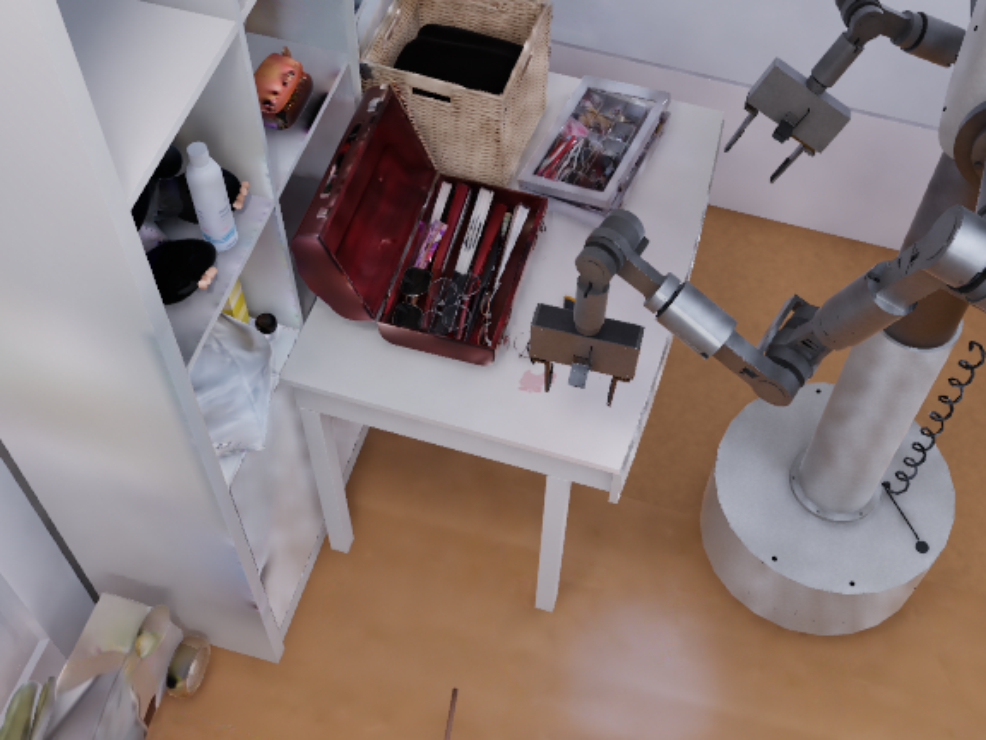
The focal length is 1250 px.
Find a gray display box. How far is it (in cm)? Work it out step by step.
Pixel: (618, 122)
Edges: (554, 120), (643, 171)
Size in pixels = √((643 − 554)² + (171 − 120)²) = 103 px
Physical size ≈ 20.7 cm
Depth = focal length × physical size / size in pixels = 1250 × 20.7 / 103 = 251.2 cm
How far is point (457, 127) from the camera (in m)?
2.324
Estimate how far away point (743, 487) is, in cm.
263.3
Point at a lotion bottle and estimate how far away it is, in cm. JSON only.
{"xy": [214, 187], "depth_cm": 180.6}
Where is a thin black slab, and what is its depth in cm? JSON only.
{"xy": [488, 269], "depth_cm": 234.0}
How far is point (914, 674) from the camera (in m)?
2.712
